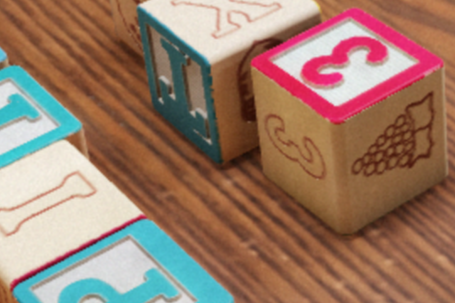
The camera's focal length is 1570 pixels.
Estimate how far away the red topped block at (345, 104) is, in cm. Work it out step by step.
Real size ≈ 4.1 cm
Opposite edges: (304, 32), (402, 203)
Size in the image = √((402 - 304)² + (203 - 32)²) = 197 px
Depth = focal length × real size / size in the image = 1570 × 4.1 / 197 = 32.7 cm
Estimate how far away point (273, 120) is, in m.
0.329
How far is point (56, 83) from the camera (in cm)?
38.2
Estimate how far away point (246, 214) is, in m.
0.335
